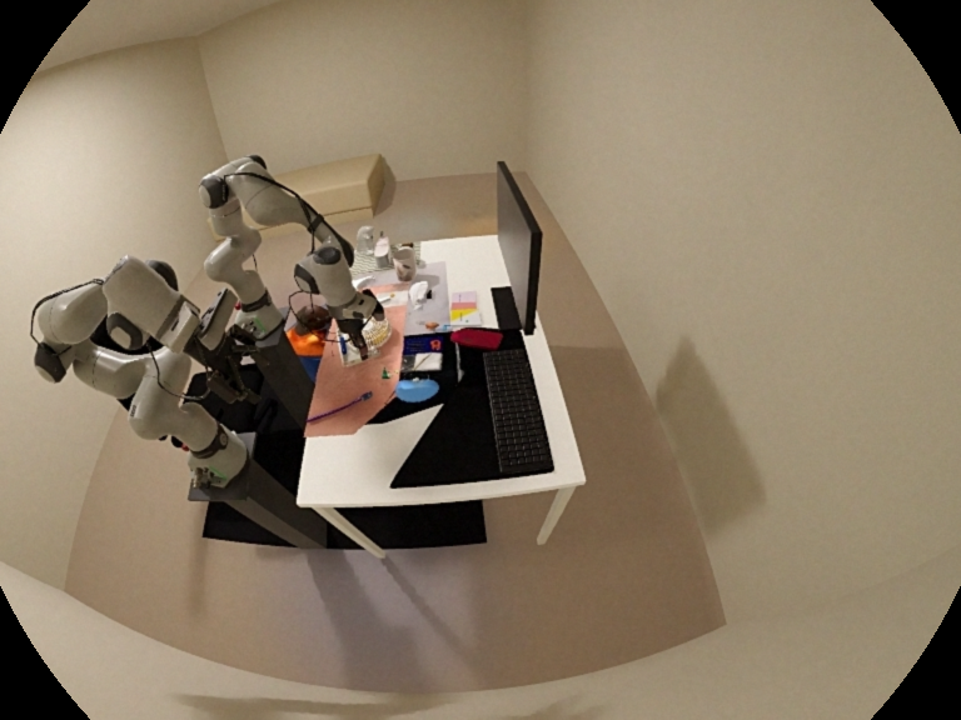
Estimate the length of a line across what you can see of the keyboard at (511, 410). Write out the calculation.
True size ≈ 12.8 cm
Opposite edges: (491, 414), (537, 407)
Size in the image = √((537 − 491)² + (414 − 407)²) = 47 px
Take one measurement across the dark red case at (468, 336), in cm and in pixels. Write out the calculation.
True size ≈ 16.3 cm
Opposite edges: (451, 334), (500, 342)
Size in the image = √((500 − 451)² + (342 − 334)²) = 50 px
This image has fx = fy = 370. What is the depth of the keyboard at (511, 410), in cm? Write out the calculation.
Distance = focal length × true size ÷ size in the image = 370 × 12.8 ÷ 47 = 100.8 cm
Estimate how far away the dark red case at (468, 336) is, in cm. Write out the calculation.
Distance = focal length × true size ÷ size in the image = 370 × 16.3 ÷ 50 = 120.6 cm
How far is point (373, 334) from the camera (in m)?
1.205
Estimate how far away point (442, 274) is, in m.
1.470
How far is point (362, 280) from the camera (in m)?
1.434
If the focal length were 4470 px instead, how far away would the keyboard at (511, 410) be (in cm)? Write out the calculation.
Distance = focal length × true size ÷ size in the image = 4470 × 12.8 ÷ 47 = 1217.4 cm
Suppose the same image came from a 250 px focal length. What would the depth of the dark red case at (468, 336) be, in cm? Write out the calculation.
Distance = focal length × true size ÷ size in the image = 250 × 16.3 ÷ 50 = 81.5 cm
